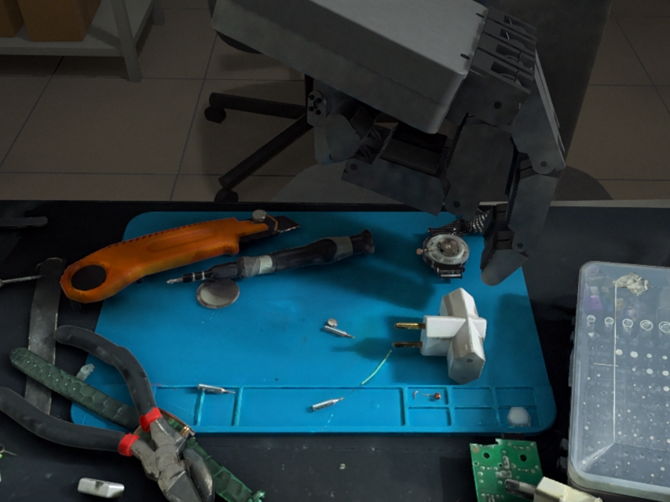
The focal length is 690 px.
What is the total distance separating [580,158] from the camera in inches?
71.02

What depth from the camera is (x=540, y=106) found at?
370 mm

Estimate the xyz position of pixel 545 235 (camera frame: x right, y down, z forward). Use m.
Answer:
(0.163, -0.012, 0.530)

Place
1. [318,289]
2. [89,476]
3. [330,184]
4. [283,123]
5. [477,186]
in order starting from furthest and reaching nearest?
[283,123] > [330,184] > [318,289] > [89,476] > [477,186]

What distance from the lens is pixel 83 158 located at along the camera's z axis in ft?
5.911

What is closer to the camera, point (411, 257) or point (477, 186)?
point (477, 186)

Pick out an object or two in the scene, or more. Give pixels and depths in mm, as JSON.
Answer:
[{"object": "orange utility knife", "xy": [195, 241], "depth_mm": 501}, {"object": "green strap wristwatch", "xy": [90, 394], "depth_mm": 422}, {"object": "black wristwatch", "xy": [461, 227], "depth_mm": 529}]

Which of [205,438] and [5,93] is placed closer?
[205,438]

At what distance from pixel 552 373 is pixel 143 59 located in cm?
198.0

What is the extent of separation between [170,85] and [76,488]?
1802mm

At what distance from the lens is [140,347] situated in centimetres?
45.3

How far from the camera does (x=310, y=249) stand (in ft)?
1.617

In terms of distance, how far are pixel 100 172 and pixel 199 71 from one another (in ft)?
1.692

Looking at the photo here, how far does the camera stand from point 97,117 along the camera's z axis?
1933 millimetres

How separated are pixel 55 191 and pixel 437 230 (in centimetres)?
141.8

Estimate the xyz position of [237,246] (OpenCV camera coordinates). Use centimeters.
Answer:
(-7.0, -0.3, 50.4)

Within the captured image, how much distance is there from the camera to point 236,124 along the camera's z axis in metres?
1.911

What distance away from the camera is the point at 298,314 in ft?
1.550
